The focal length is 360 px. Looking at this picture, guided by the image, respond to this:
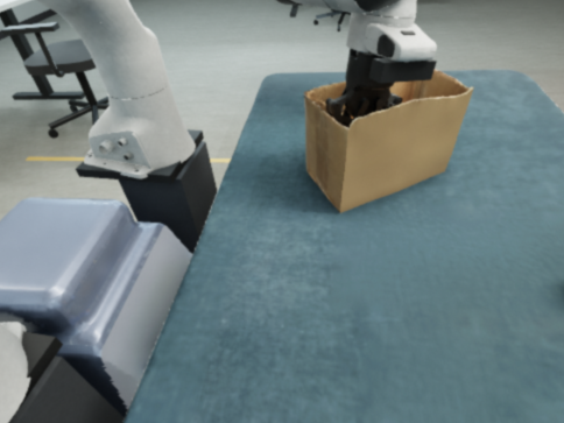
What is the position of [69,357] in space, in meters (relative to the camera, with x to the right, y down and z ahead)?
(-0.300, 0.205, 0.503)

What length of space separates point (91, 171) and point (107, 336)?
0.344 m

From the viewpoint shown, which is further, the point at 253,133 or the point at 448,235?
the point at 253,133

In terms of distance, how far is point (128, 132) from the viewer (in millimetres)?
646

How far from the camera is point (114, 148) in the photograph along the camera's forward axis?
0.687 metres

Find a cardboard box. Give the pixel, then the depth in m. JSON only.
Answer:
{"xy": [422, 117], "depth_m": 0.537}

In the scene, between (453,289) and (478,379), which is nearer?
(478,379)

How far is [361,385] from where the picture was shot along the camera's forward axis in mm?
385

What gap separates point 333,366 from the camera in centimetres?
40.2

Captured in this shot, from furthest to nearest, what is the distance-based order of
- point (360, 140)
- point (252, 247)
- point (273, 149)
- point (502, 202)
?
1. point (273, 149)
2. point (502, 202)
3. point (252, 247)
4. point (360, 140)

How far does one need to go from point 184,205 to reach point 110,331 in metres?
0.293

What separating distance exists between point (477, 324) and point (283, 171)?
40.9 centimetres

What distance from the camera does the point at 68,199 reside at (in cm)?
61.7

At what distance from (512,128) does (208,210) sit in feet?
2.262

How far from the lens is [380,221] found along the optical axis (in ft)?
1.866

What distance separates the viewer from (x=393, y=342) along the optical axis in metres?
0.418

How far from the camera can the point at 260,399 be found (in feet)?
1.249

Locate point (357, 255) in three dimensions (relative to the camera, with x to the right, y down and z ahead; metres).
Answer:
(0.110, 0.065, 0.520)
